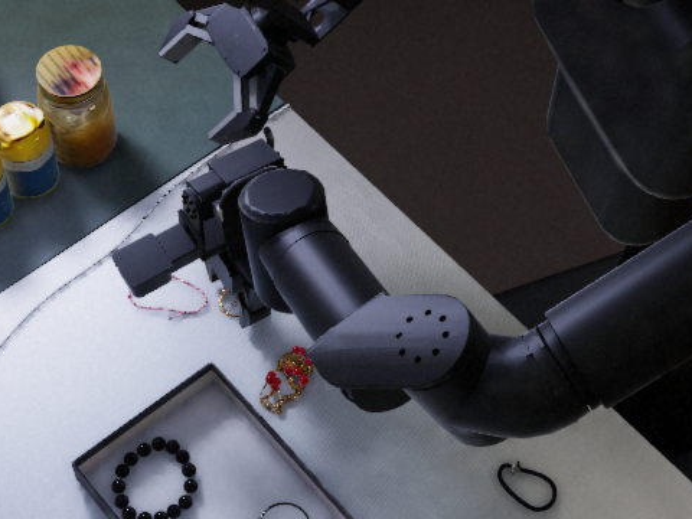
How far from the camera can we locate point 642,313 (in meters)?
0.937

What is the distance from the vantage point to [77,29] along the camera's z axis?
1639 millimetres

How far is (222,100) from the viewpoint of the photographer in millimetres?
1595

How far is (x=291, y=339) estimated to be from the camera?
143.0cm

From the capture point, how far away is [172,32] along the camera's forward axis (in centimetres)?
134.3

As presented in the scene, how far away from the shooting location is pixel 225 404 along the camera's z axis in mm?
1382

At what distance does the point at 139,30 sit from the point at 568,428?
0.721 meters

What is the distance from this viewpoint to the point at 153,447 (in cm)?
134.1

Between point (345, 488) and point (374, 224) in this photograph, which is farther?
point (374, 224)

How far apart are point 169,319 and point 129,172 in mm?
205

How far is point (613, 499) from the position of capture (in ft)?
4.448

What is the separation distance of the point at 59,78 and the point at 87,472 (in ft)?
1.395

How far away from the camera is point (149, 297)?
56.95 inches

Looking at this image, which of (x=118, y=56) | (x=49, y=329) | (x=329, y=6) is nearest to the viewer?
(x=329, y=6)

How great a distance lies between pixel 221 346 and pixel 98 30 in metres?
0.470

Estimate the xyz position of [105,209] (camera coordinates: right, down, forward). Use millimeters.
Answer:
(-274, -57, 1503)

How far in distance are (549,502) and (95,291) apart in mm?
537

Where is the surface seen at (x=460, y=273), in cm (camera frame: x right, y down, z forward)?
(12.9, 1.5, 148.7)

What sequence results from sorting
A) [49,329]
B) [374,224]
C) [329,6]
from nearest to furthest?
1. [329,6]
2. [49,329]
3. [374,224]

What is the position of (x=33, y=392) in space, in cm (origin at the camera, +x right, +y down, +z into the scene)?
(-32.7, 14.0, 137.9)

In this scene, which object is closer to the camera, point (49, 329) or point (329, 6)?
point (329, 6)

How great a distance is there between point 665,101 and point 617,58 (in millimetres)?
67
